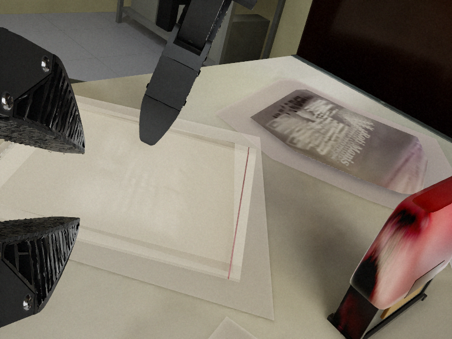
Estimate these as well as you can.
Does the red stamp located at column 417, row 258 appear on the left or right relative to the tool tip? right
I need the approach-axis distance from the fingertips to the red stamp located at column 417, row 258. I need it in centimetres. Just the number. 5
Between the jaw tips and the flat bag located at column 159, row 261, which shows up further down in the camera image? the flat bag located at column 159, row 261
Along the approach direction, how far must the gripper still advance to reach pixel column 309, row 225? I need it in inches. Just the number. 6
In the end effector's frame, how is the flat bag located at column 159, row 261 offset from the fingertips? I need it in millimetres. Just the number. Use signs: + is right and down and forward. (19, 41, 75)
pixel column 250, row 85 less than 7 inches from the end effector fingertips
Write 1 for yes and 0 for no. 0
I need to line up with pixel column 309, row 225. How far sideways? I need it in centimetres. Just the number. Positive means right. 11
